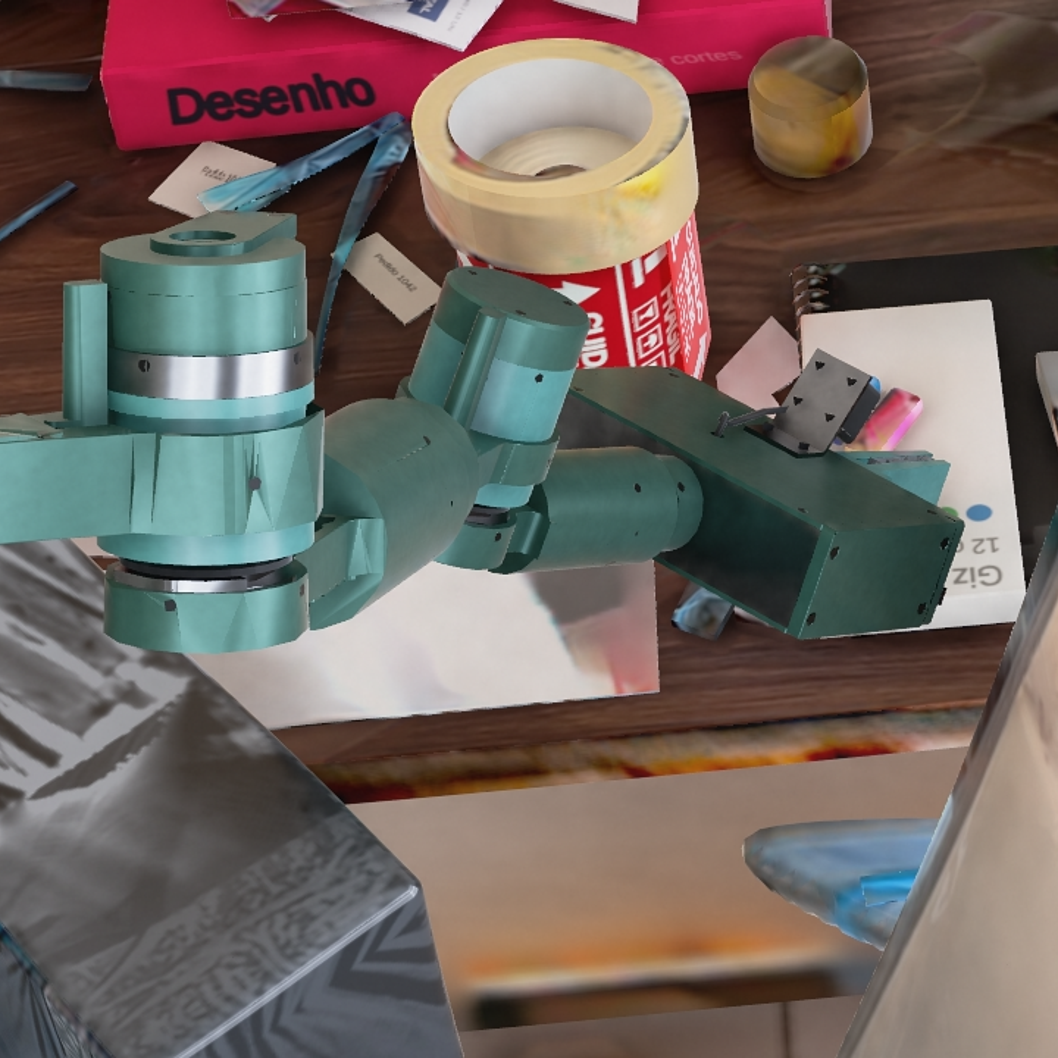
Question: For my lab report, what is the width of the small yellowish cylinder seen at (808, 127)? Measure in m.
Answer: 0.05m.

